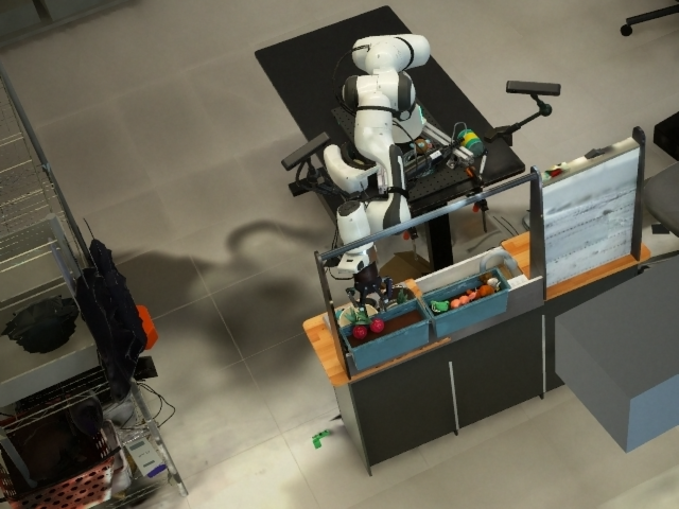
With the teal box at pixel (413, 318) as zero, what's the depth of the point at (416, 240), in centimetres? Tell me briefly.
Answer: Close to 123 centimeters.
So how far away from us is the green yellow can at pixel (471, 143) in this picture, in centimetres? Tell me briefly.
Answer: 355 centimeters or so.
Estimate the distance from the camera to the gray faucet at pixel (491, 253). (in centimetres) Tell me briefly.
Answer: It's about 317 centimeters away.
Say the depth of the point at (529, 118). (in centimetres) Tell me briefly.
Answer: Its depth is about 354 centimeters.
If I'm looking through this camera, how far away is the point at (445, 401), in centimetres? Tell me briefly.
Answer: Its depth is about 348 centimeters.
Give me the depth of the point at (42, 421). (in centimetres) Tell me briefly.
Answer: 332 centimeters from the camera.
